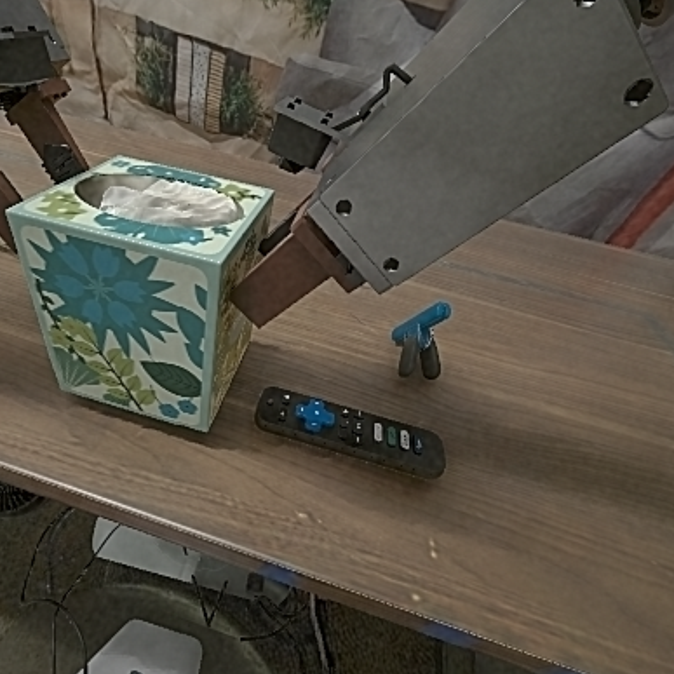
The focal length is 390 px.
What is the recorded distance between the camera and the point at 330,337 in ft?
1.321

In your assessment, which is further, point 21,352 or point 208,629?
point 208,629

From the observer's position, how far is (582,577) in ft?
0.912

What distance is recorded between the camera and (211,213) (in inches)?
8.45

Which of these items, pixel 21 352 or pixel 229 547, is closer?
pixel 229 547

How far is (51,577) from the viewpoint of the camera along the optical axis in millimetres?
740

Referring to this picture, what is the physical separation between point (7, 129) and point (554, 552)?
3.124 ft

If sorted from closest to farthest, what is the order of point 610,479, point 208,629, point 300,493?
1. point 300,493
2. point 610,479
3. point 208,629

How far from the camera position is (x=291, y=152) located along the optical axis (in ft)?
0.624

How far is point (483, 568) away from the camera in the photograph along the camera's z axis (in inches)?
10.10

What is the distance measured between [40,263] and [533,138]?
212 mm

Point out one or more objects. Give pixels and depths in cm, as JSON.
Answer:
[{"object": "black tv remote", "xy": [363, 441], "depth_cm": 27.9}, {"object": "floral tissue box", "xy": [159, 352], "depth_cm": 20.6}, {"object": "white tissue", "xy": [197, 211], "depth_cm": 21.1}]

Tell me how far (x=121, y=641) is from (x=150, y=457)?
0.716m

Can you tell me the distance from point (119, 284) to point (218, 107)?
68.5cm

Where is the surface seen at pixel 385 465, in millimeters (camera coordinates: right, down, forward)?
(24, 95, 282)

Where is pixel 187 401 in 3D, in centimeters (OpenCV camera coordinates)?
(-10.1, 4.3, 22.6)

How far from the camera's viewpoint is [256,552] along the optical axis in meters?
0.209

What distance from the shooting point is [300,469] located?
0.266 m
